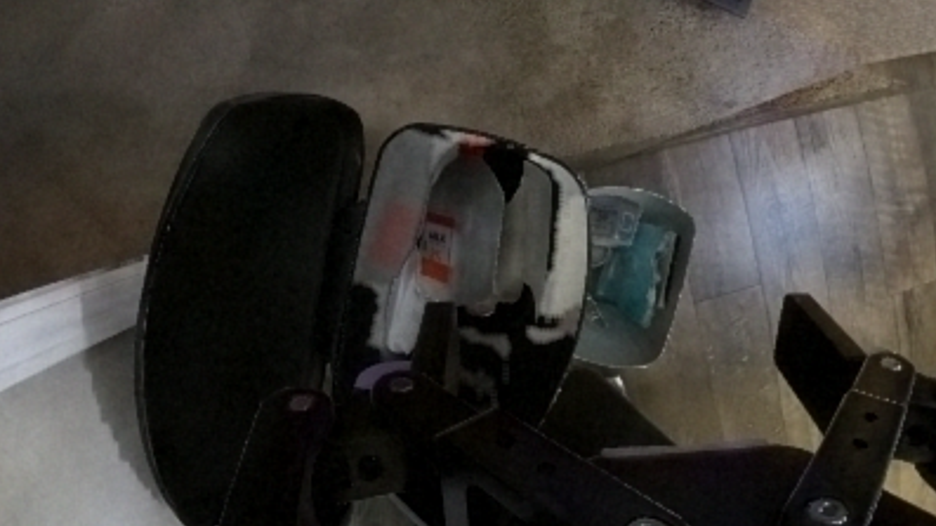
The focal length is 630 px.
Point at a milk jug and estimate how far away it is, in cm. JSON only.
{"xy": [463, 213], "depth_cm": 92.8}
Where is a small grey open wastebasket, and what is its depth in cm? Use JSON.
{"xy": [633, 350], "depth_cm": 105.8}
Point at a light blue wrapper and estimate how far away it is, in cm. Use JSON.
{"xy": [635, 277], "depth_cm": 115.3}
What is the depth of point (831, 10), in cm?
118.8
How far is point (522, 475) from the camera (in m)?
0.083
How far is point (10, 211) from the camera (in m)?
1.202
